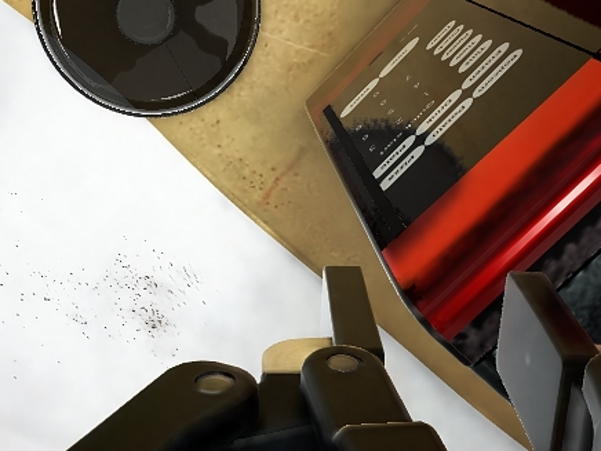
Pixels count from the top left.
How far off is point [123, 228] from whoever took this picture?
[a] 36.2 centimetres
[b] 115.3 centimetres
[c] 78.3 centimetres
[d] 53.2 centimetres
[d] 53.2 centimetres
How far off is point [77, 406] from whoever took this picture?
[a] 117.9 centimetres
[b] 499.9 centimetres
[c] 57.3 centimetres
[d] 242.8 centimetres
[c] 57.3 centimetres
How far off is point [524, 231] from whoever took this picture?
[a] 12.9 centimetres
[b] 24.8 centimetres
[b] 24.8 centimetres
How far off is point [181, 344] from whoever took this picture?
[a] 56.5 centimetres
[b] 32.4 centimetres
[a] 56.5 centimetres
How far off is point [164, 413] from whoever took this picture?
[a] 5.3 centimetres
[b] 1.2 centimetres
[c] 11.0 centimetres
[d] 2.5 centimetres
[c] 11.0 centimetres
How far off is point [399, 382] from whoever took this picture?
[a] 112.4 centimetres
[b] 59.5 centimetres
[b] 59.5 centimetres
